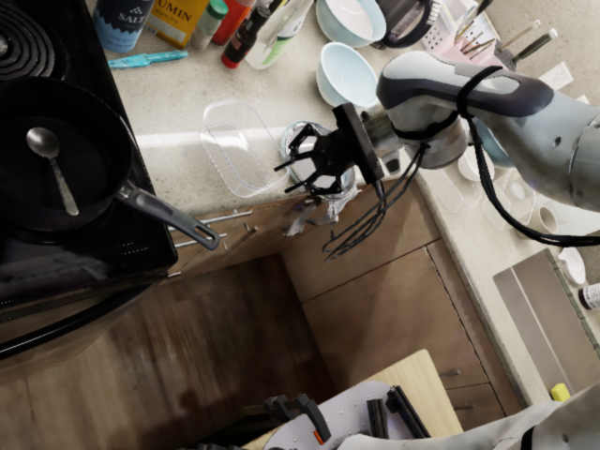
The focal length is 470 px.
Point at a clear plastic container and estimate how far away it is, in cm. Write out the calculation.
Position in the image: (241, 134)
Opposite edges: (213, 102), (268, 192)
Apparent size = sqrt((268 - 213)**2 + (192 - 102)**2) = 105 px
Actual size ~ 20.0 cm
Depth = focal length * actual size / apparent size = 470 * 20.0 / 105 = 89.5 cm
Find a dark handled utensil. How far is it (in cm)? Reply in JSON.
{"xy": [550, 37], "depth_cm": 128.2}
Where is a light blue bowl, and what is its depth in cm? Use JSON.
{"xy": [324, 22], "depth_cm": 122.7}
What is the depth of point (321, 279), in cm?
173.0
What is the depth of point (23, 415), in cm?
130.0
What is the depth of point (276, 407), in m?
0.921
